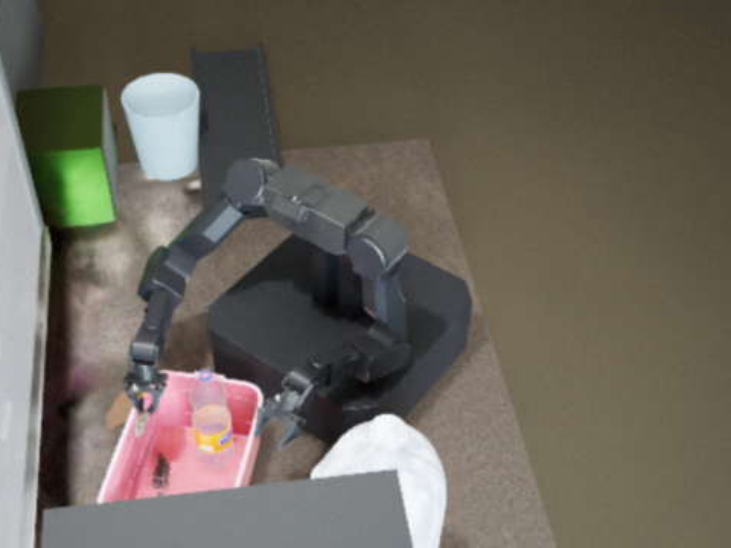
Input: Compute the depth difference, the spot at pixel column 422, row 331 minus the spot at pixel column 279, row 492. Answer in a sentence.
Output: The spot at pixel column 422, row 331 is 3.2 ft farther back.
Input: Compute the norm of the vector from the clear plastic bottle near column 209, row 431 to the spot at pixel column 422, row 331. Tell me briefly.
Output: Straight line: 2.2 ft.
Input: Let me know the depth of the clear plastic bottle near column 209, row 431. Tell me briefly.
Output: Maybe 9.5 ft.
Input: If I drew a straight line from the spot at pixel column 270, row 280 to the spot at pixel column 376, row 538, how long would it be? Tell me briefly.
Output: Estimated: 4.3 ft.
